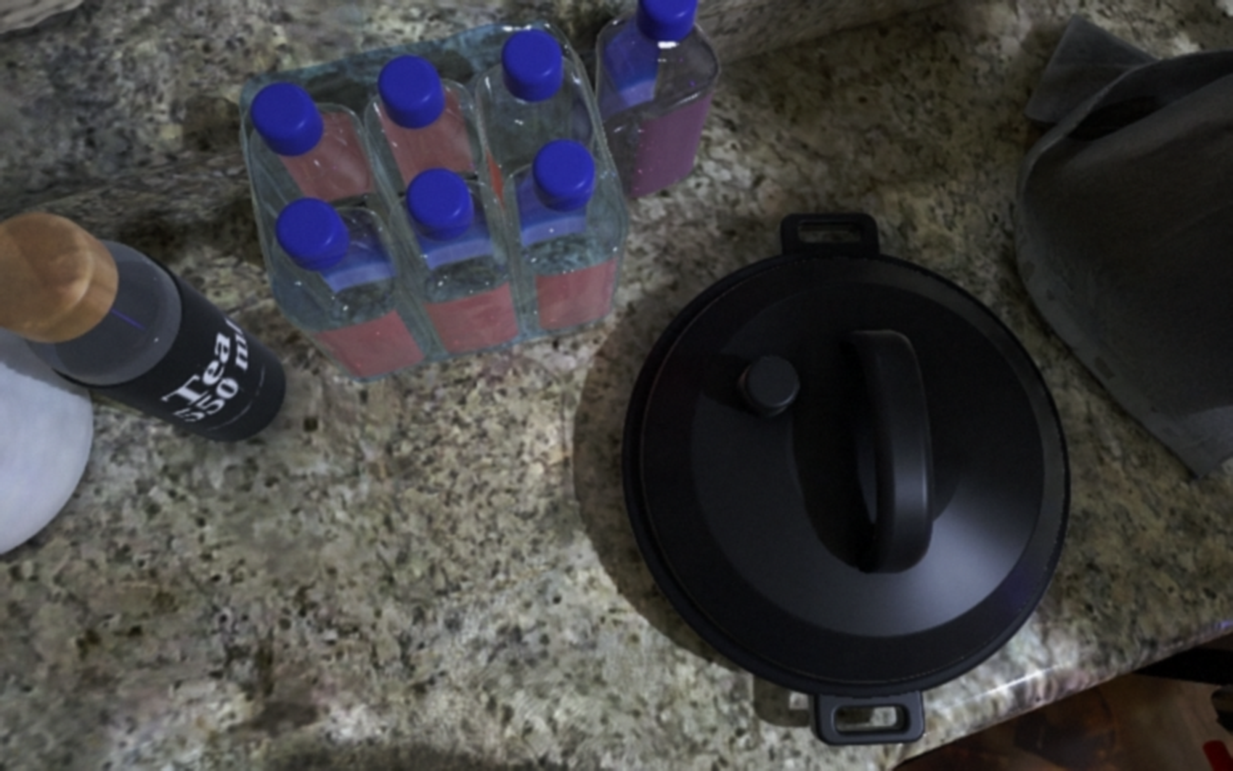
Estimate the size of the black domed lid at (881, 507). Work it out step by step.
Real size ≈ 27.1 cm
Endpoints: (674, 317), (1017, 631)
Size in the image = √((1017 − 674)² + (631 − 317)²) = 465 px
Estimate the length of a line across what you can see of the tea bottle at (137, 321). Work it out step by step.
Real size ≈ 6.8 cm
Endpoints: (104, 396), (163, 264)
Size in the image = √((163 − 104)² + (396 − 264)²) = 145 px
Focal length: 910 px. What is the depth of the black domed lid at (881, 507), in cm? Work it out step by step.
Depth = focal length × real size ÷ size in the image = 910 × 27.1 ÷ 465 = 53.0 cm
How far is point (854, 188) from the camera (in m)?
0.640
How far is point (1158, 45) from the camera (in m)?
0.678
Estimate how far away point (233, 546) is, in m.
0.566
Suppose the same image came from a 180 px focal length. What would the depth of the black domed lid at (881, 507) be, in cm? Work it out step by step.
Depth = focal length × real size ÷ size in the image = 180 × 27.1 ÷ 465 = 10.5 cm
